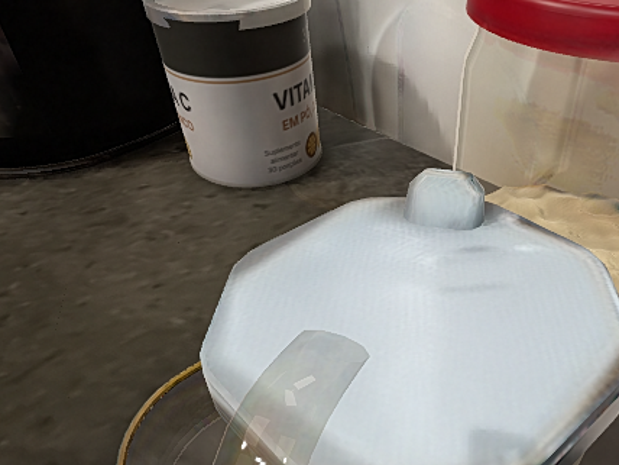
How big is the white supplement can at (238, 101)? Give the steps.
Real size ≈ 9.9 cm
Edges: (229, 22), (248, 188)
Size in the image = sqrt((248 - 229)^2 + (188 - 22)^2) = 167 px
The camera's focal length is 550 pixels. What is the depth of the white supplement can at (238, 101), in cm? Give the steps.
Depth = focal length * real size / size in the image = 550 * 9.9 / 167 = 32.6 cm
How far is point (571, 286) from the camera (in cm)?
11.3
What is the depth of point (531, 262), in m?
0.119
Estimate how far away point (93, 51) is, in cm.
34.4
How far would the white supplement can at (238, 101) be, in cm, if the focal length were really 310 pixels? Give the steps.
Depth = focal length * real size / size in the image = 310 * 9.9 / 167 = 18.4 cm
